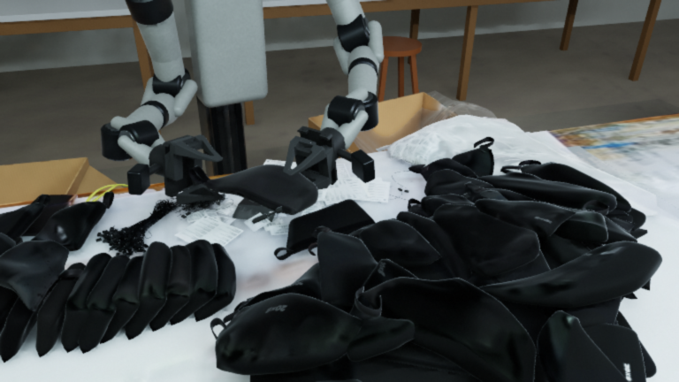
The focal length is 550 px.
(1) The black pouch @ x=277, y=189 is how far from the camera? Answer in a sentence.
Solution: Its depth is about 85.7 centimeters.
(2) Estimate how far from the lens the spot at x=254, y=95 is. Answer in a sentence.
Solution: The depth is 137.9 centimeters.
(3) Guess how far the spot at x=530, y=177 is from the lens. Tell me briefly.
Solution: Depth: 113.4 centimeters.
